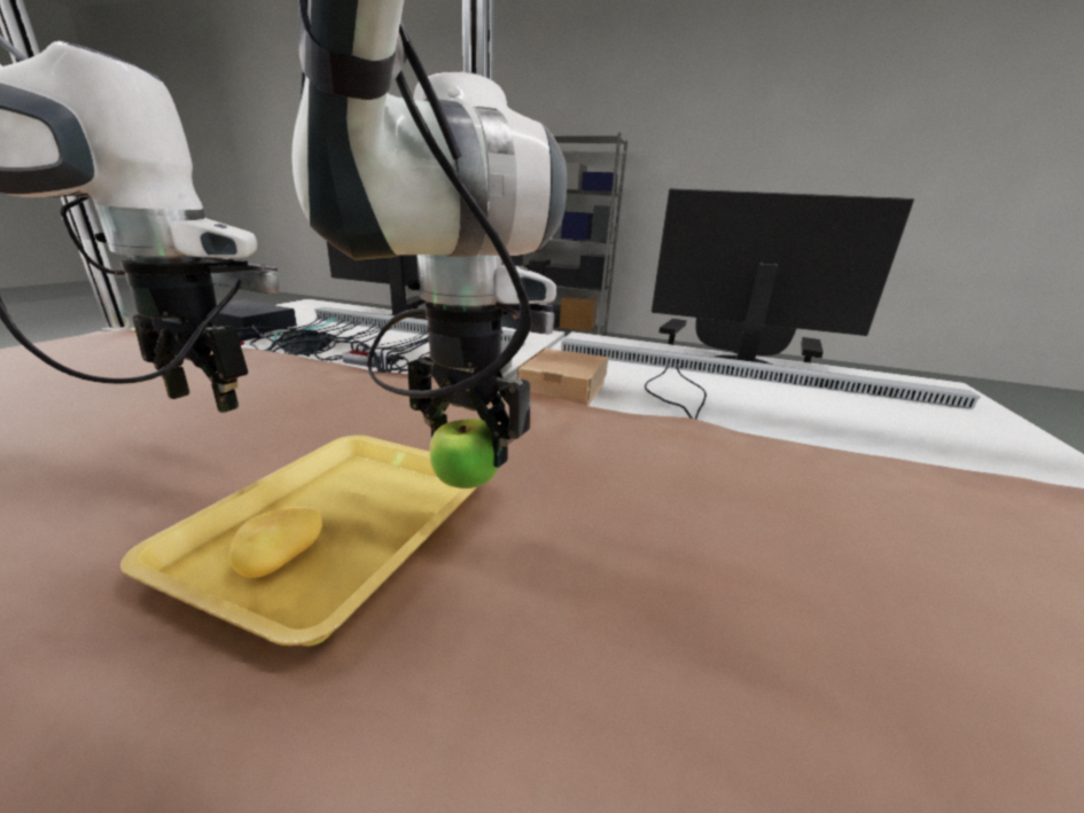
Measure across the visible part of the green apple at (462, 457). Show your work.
True size ≈ 8.0 cm
Edges: (457, 420), (467, 488)
Apparent size = √((467 - 457)² + (488 - 420)²) = 69 px
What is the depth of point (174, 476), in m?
0.645
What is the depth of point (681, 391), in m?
1.134
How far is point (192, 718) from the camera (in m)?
0.347
